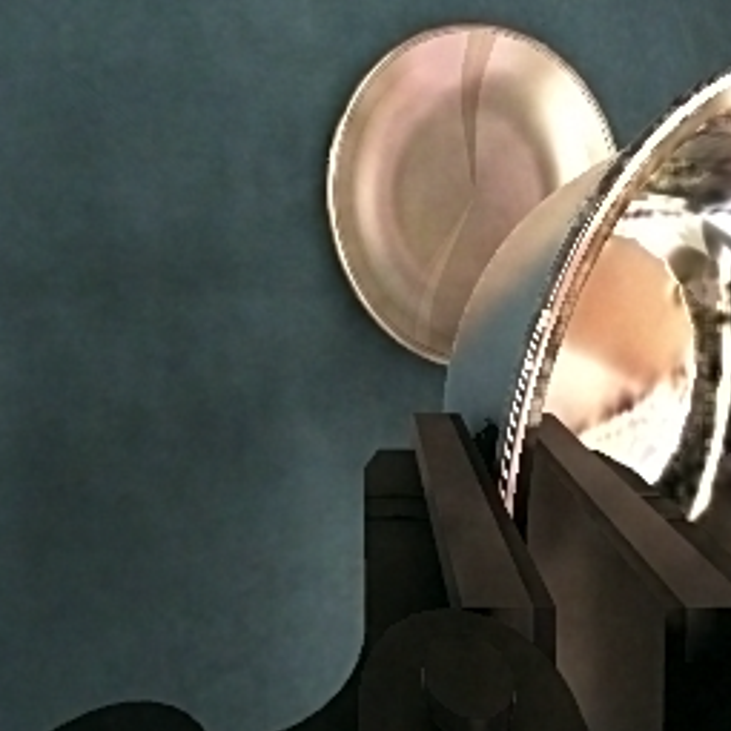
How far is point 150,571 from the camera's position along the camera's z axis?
0.180m

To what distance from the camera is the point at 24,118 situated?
0.124m

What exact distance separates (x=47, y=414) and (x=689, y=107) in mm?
178

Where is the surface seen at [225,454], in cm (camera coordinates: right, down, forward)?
(-4.9, 2.5, 17.8)

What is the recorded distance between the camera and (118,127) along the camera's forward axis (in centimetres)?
13.3

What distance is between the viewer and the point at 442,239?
18.4 cm

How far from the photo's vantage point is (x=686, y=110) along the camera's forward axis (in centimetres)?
5.4

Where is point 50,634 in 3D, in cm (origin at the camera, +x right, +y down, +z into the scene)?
(-9.8, 7.5, 17.4)

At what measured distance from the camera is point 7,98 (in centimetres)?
12.1

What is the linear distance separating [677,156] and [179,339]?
0.150 m

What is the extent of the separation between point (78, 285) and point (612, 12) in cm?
25.6

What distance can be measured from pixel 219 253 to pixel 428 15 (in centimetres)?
12.6

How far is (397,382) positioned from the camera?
0.642 ft

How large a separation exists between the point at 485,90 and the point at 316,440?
6.08 inches

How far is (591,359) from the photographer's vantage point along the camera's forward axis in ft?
0.390

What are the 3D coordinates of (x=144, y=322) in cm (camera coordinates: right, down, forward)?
(-7.3, -1.8, 15.5)

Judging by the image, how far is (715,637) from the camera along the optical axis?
0.041 metres
